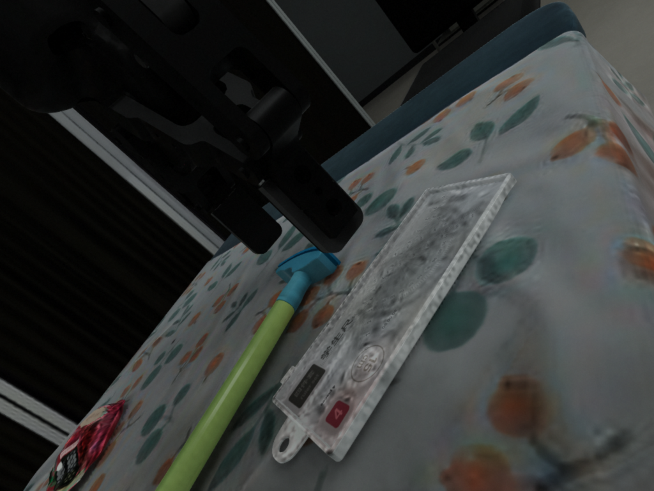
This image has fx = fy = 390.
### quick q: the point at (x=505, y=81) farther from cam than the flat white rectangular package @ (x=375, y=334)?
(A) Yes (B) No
(A) Yes

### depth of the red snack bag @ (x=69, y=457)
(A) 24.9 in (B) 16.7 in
(B) 16.7 in

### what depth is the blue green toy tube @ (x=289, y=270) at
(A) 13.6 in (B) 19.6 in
(A) 13.6 in

